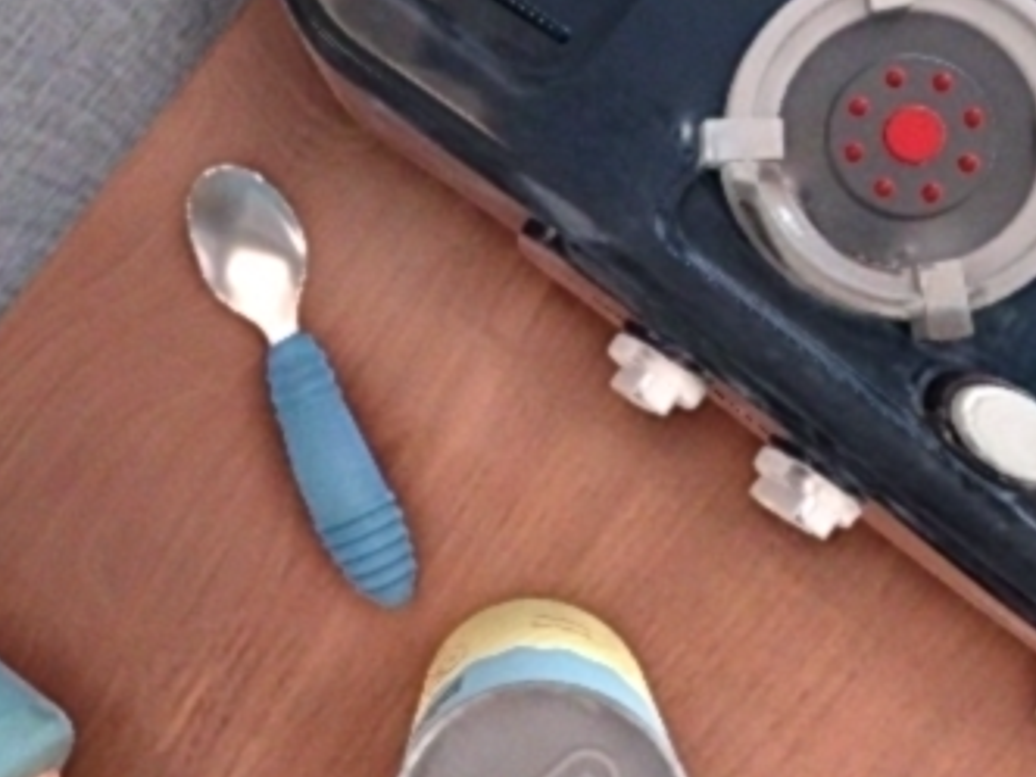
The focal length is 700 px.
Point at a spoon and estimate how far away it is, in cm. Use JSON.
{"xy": [344, 503], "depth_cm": 19.0}
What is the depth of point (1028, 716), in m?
0.19
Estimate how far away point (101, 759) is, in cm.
20.7
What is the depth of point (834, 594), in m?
0.20
